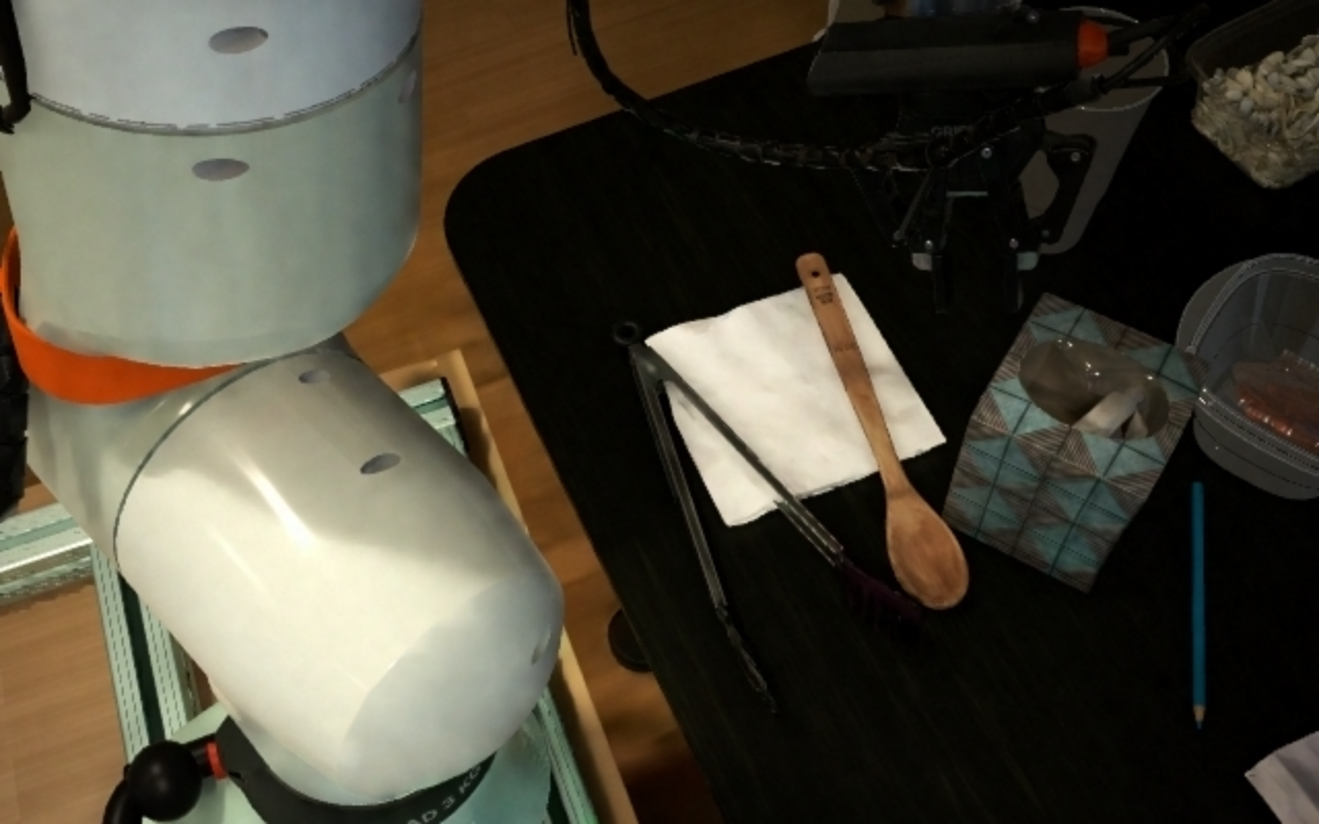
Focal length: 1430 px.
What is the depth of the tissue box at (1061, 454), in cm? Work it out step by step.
Physical size ≈ 16.8 cm
Edges: (1012, 555), (1125, 325)
Apparent size = √((1125 - 1012)² + (555 - 325)²) = 256 px
Distance from the camera = focal length × physical size / apparent size = 1430 × 16.8 / 256 = 93.8 cm
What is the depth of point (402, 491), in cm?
43.8
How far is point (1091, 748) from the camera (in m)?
0.875
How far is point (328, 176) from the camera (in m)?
0.347
